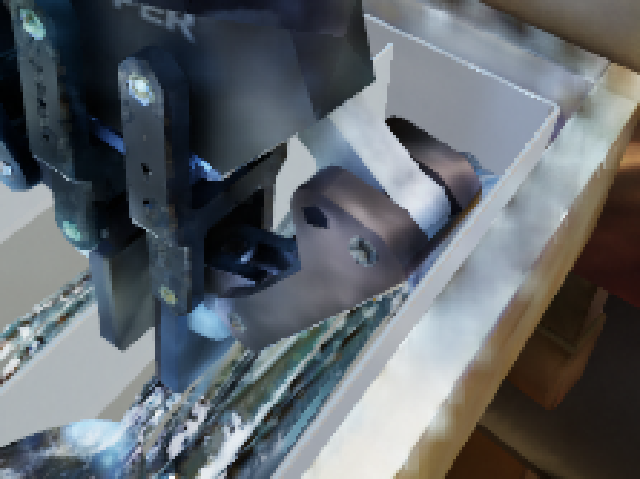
1. Need the closer of point (21, 141) and the utensil @ (193, 466) to the camera.
A) point (21, 141) B) the utensil @ (193, 466)
A
2. whether point (216, 331) is farther from the viewer than point (219, 457)
A) No B) Yes
A
3. Need depth of point (15, 451) from the camera.
A) 2.6 centimeters B) 5.5 centimeters C) 24.8 centimeters D) 11.7 centimeters
C
4. If I'm looking through this camera, how far away is point (285, 4)?
A) 29.4 centimeters B) 13.6 centimeters
B
5. Roughly how far is the utensil @ (193, 466) from point (176, 182) in the actual scene?
A) 10.8 centimeters B) 15.4 centimeters C) 5.3 centimeters D) 7.6 centimeters
A
